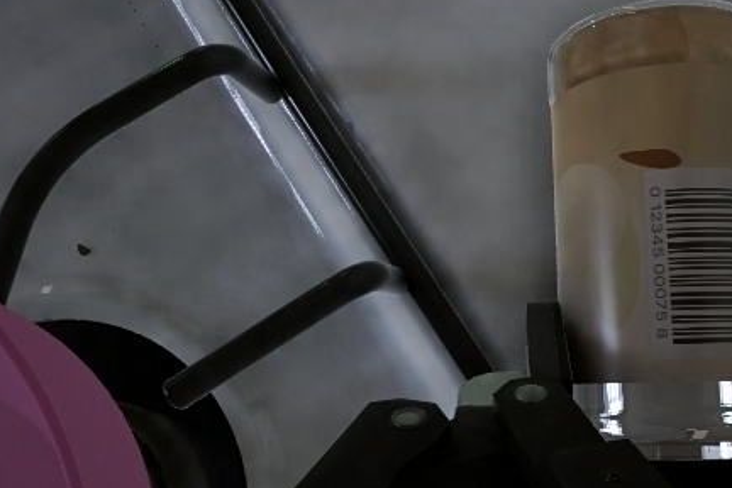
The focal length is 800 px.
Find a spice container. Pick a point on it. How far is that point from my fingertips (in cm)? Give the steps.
Where the fingertips would meet: at (662, 338), depth: about 16.8 cm
Spice container: at (644, 143), depth: about 14.3 cm
Ahead = object depth - fingertip depth = 14.3 - 16.8 = -2.5 cm
Right of the fingertips: about -0.9 cm
Down from the fingertips: about -3.7 cm
Total distance = sqrt(ahead^2 + right^2 + down^2) = sqrt((-2.5)^2 + (-0.9)^2 + (-3.7)^2) = 4.6 cm
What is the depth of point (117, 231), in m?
0.216
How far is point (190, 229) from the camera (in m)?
0.216
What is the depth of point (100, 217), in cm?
21.7
